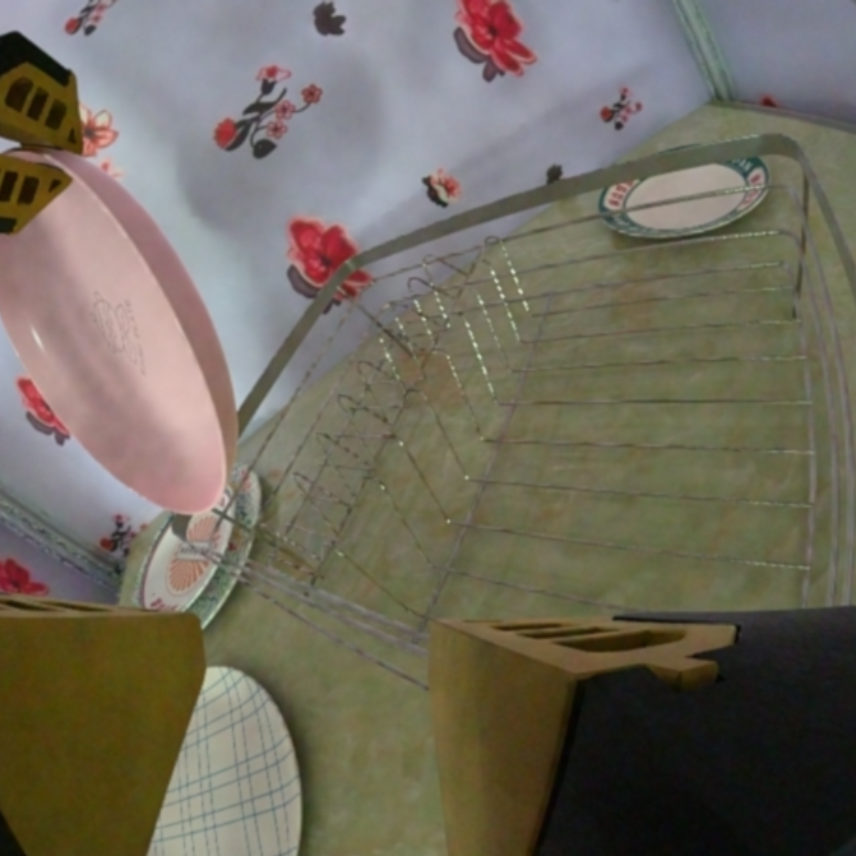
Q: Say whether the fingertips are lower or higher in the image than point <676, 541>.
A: Lower.
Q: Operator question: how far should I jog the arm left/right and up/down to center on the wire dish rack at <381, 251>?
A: Right by 0.019 metres, up by 0.188 metres.
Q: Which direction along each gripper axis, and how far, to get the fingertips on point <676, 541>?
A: Right by 0.170 metres, down by 0.023 metres, forward by 0.129 metres.
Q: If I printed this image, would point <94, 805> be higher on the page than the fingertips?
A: No.
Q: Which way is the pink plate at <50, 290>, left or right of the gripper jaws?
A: Left.
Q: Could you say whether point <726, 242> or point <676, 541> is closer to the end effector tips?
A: Point <676, 541>.
